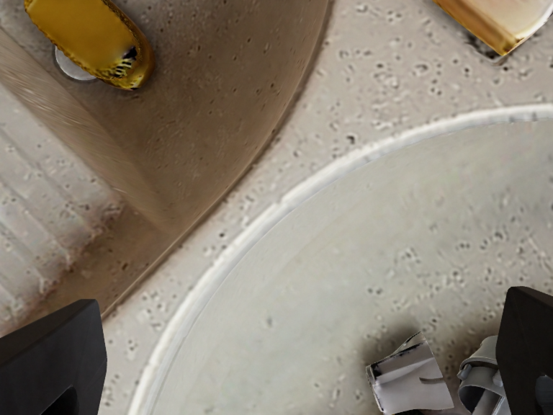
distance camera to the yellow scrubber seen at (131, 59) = 20.2 in
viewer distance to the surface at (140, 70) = 21.0 in
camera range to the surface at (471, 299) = 20.0 in
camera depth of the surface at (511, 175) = 16.1 in
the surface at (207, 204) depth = 15.7 in
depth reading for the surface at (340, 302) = 18.8 in
